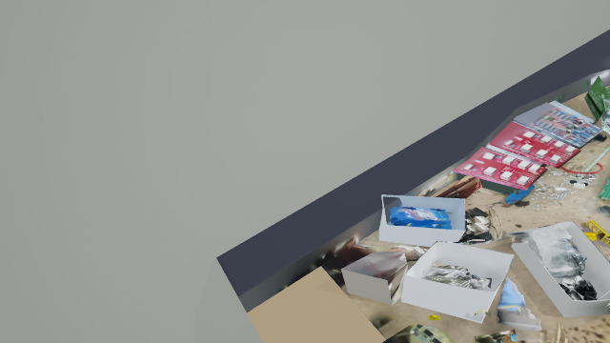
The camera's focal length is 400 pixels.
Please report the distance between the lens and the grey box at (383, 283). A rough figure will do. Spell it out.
seventy-eight centimetres
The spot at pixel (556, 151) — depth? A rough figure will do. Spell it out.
one hundred two centimetres
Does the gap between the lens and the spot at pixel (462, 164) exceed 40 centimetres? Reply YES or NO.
YES
